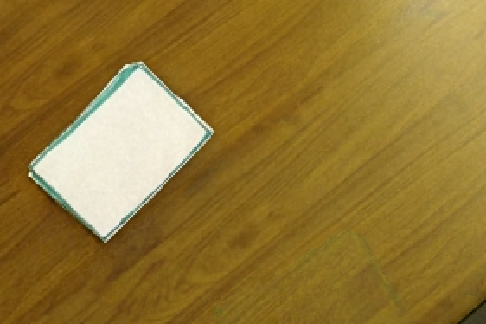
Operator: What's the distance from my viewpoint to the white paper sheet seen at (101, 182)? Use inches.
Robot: 39.1
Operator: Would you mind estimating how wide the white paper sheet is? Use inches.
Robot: 4.1
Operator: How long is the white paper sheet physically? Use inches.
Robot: 5.9
